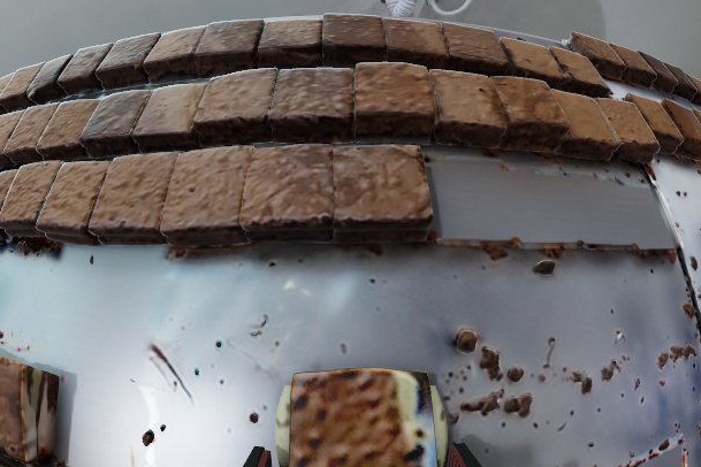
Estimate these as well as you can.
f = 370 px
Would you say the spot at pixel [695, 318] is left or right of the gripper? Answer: For the spot at pixel [695, 318], it's right.
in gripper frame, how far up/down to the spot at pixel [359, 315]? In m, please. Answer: It's 0.06 metres up.
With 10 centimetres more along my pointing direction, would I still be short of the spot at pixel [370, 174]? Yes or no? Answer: No.
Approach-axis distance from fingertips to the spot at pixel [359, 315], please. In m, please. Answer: 0.05 metres or so.
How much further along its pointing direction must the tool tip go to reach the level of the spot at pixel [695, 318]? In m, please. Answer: Close to 0.04 metres.
